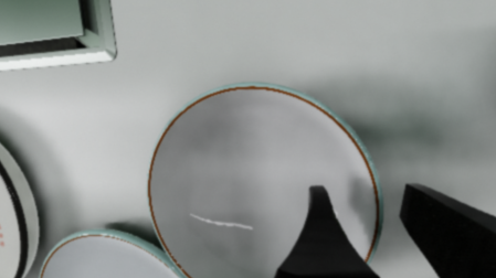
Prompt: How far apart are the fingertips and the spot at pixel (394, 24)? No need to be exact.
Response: Approx. 10 centimeters

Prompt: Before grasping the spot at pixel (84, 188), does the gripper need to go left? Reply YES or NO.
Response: YES

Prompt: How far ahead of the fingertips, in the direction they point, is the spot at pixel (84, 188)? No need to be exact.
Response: Approx. 7 centimeters

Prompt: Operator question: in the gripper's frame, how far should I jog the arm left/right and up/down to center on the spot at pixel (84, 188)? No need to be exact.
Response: Left: 21 centimeters, down: 4 centimeters

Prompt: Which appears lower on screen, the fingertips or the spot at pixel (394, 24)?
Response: The fingertips

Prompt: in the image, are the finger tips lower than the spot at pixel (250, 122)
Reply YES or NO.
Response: YES

